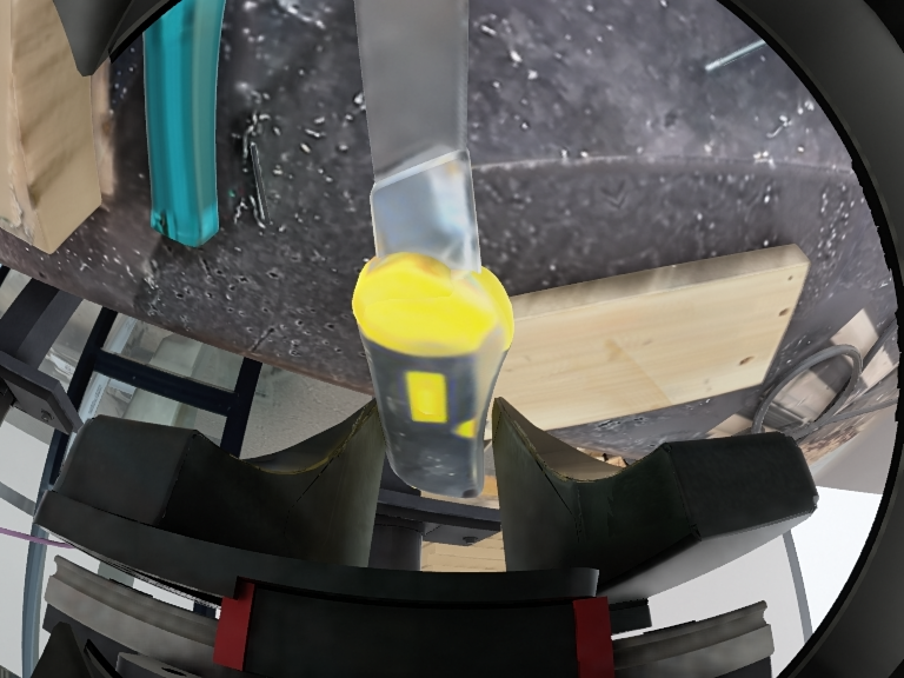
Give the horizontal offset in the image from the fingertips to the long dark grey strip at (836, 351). Close to 0.280 m right.
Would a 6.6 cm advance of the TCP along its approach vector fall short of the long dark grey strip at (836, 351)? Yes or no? No.
